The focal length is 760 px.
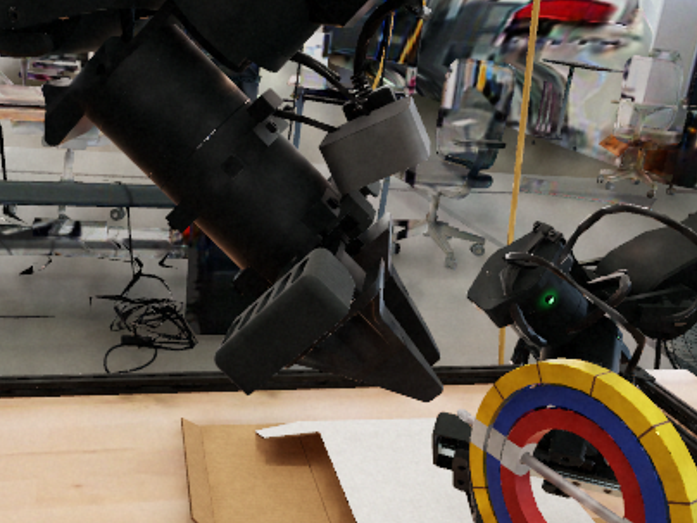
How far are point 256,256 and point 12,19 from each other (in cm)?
13.7

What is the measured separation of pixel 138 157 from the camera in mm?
322

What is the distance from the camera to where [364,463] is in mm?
728

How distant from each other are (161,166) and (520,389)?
20.9cm

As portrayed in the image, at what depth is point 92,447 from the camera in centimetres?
78.3

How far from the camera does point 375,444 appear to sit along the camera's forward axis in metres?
0.762

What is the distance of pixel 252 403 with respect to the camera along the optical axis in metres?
0.915

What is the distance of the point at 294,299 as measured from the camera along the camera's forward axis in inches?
10.37

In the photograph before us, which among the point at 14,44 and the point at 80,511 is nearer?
the point at 14,44

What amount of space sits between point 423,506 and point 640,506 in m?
0.360

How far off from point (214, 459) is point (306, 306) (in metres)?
0.571

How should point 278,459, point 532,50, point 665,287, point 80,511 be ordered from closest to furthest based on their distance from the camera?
point 665,287 → point 80,511 → point 278,459 → point 532,50

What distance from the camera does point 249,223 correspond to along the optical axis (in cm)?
32.1

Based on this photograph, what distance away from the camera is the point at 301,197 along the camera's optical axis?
32.4 centimetres

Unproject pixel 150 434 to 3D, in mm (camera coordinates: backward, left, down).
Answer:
(-822, 218, 190)

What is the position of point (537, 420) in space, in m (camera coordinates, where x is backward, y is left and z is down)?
(-0.381, -0.094, 0.079)

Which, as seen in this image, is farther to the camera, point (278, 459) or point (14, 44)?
point (278, 459)
